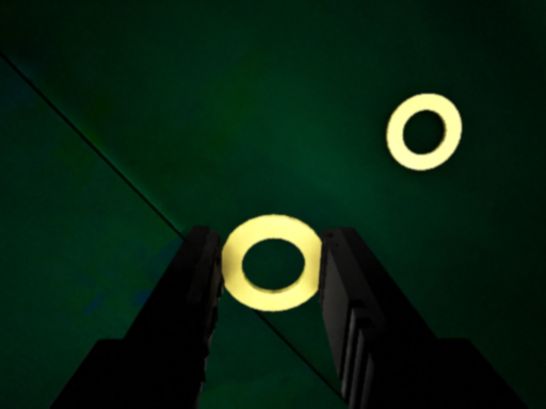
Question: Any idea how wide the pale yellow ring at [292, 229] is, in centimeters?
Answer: about 2.1 centimeters

